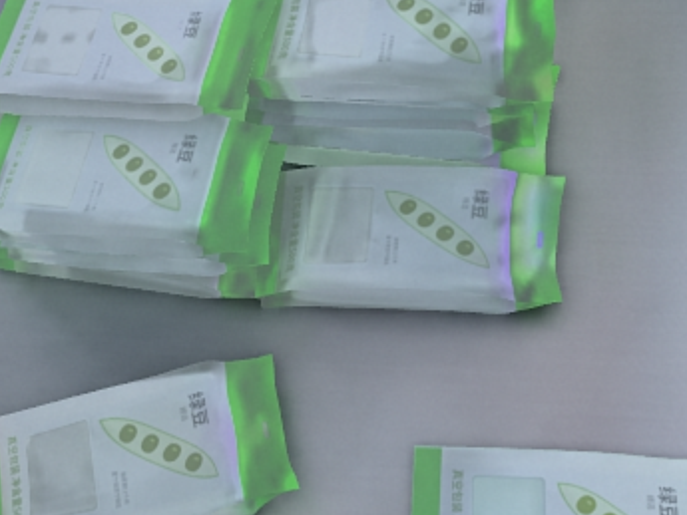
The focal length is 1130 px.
The segment joining the point at 608,104 and the finished pack @ 407,253 has a length of twenty-six centimetres.
The segment joining the point at 686,436 and the point at 220,168 has a length of forty-six centimetres.
The segment joining the point at 178,331 and the point at 337,287 has a length of sixteen centimetres.
The segment joining the point at 331,134 and the point at 295,392 has a length of twenty-five centimetres.
In camera coordinates, the point at 686,436 has a depth of ninety-three centimetres.
